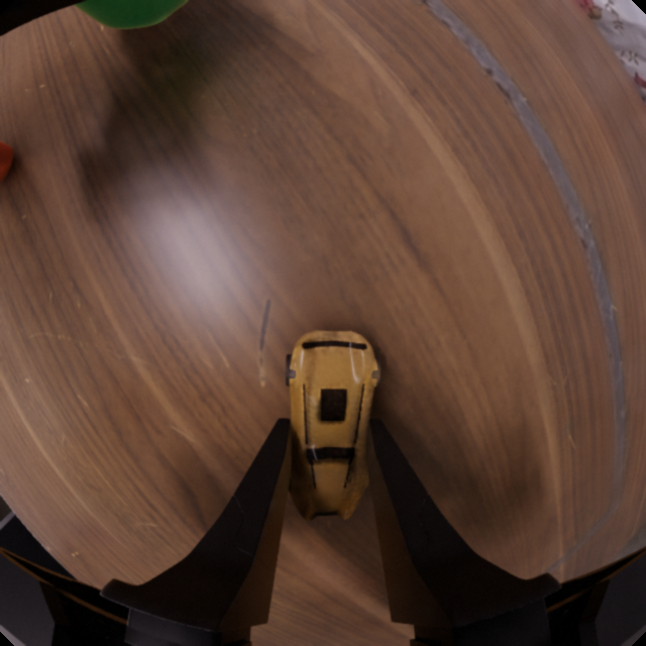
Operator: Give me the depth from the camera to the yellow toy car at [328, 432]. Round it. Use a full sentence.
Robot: The distance between the lens and the yellow toy car at [328, 432] is 4 inches.
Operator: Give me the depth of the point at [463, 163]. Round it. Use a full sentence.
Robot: The distance between the lens and the point at [463, 163] is 5 inches.
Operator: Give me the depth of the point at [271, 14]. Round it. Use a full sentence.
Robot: The distance between the lens and the point at [271, 14] is 4 inches.
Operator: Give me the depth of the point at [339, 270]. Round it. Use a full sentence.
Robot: The distance between the lens and the point at [339, 270] is 5 inches.
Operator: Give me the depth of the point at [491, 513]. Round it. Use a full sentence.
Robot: The distance between the lens and the point at [491, 513] is 6 inches.
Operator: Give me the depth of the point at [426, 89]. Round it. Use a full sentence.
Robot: The distance between the lens and the point at [426, 89] is 5 inches.
